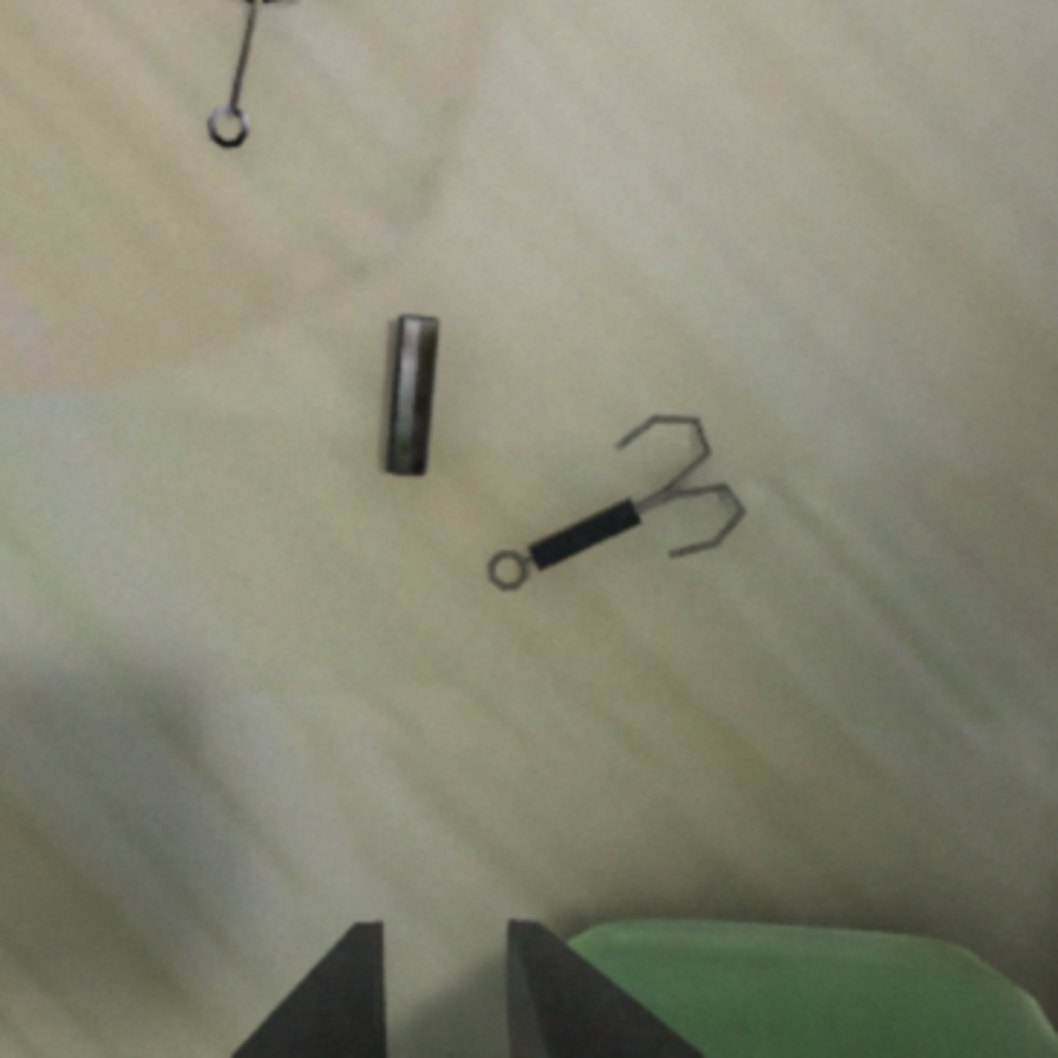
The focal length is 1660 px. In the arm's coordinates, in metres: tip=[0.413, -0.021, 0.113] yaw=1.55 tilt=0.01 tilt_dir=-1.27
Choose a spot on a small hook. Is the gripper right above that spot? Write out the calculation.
Small hook: pixel (549, 549)
Where the gripper would land: (426, 631)
Gap right in the image ≈ 0.013 m
Gap up in the image ≈ 0.009 m
Image right, in the arm's axes = (cos(yaw), sin(yaw)) = (cos(1.55), sin(1.55)) = (0.021, 1.000)
Image up, in the arm's axes = (-sin(yaw), cos(yaw)) = (-1.000, 0.021)
Move = gap right · image right + gap up · image up = 0.013 · (0.021, 1.000) + 0.009 · (-1.000, 0.021) = (-0.009, 0.013) m
Target = tip + move = (0.413, -0.021) + (-0.009, 0.013) = (0.404, -0.008) m
Distance to move = √((-0.009)² + 0.013²) = 0.016 m
Lined up (within 0.02 m)? 0.016 < 0.02, so yes
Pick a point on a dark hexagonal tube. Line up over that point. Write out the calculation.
Dark hexagonal tube: pixel (419, 356)
Where the gripper would land: (426, 631)
Gap right in the image ≈ -0.001 m
Gap up in the image ≈ 0.030 m
Image right, in the arm's axes = (cos(yaw), sin(yaw)) = (cos(1.55), sin(1.55)) = (0.021, 1.000)
Image up, in the arm's axes = (-sin(yaw), cos(yaw)) = (-1.000, 0.021)
Move = gap right · image right + gap up · image up = -0.001 · (0.021, 1.000) + 0.030 · (-1.000, 0.021) = (-0.030, 0.000) m
Target = tip + move = (0.413, -0.021) + (-0.030, 0.000) = (0.383, -0.021) m
Distance to move = √((-0.030)² + 0.000²) = 0.030 m
Lined up before moving (within 0.02 m)? 0.030 ≥ 0.02, so no
